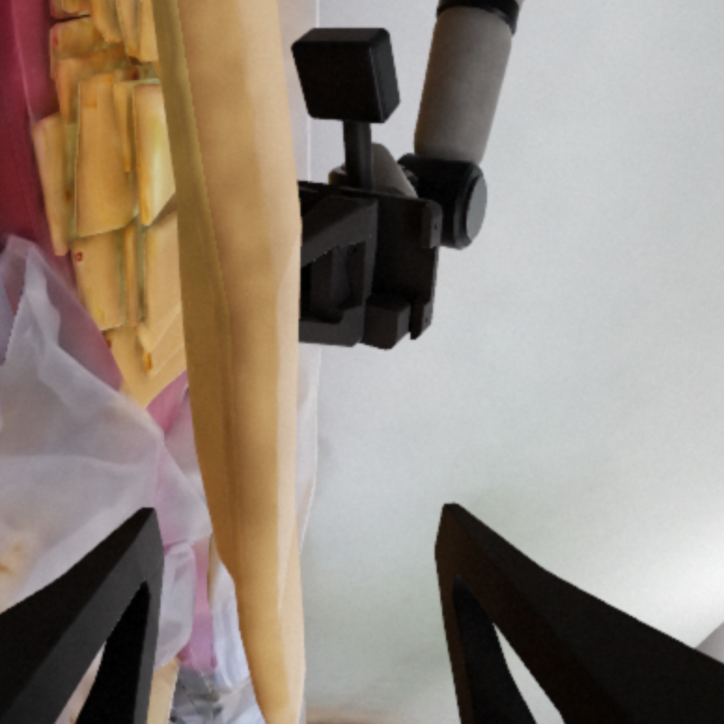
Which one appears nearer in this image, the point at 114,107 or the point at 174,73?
the point at 174,73

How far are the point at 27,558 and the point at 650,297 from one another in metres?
1.393

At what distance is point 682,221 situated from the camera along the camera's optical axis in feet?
3.971

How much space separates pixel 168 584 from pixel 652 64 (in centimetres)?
125.9

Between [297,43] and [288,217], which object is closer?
[288,217]

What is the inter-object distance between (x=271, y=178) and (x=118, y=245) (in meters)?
0.485

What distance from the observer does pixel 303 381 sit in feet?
3.782

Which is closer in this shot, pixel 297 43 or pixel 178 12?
pixel 178 12

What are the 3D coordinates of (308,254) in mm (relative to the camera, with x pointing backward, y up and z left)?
(-229, 42, 21)

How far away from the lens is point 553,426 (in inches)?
64.23

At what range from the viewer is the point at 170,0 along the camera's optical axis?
7.4 cm

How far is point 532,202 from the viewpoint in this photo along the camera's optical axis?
1.209 metres

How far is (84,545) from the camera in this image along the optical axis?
0.546m

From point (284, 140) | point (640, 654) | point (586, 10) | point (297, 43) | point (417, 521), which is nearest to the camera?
point (640, 654)

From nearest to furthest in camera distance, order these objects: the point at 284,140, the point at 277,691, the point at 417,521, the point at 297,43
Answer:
the point at 284,140, the point at 277,691, the point at 297,43, the point at 417,521

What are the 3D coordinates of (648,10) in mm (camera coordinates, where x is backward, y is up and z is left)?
(-924, 679, -576)

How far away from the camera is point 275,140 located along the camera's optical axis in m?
0.113

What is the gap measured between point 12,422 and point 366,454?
1347 mm

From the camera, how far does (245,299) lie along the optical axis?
0.324ft

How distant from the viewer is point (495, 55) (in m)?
0.382

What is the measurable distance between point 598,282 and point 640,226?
17.3cm

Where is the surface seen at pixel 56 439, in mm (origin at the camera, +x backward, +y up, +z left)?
(-496, -73, 283)

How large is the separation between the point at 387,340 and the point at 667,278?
1.290 m
